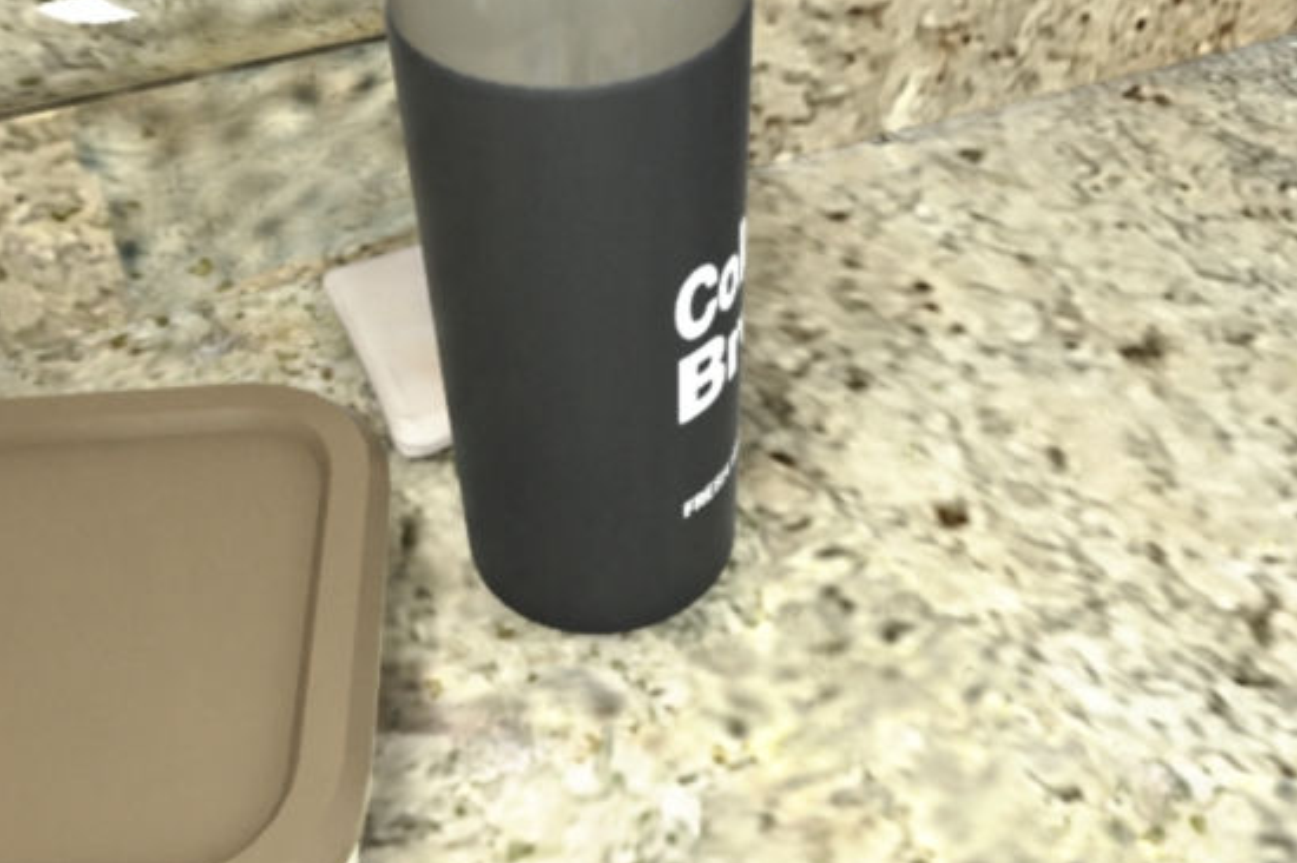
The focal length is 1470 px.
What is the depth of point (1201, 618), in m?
0.37
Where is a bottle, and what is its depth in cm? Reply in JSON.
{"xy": [607, 24], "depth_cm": 25.0}
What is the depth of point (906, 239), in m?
0.48
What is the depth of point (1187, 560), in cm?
38.4
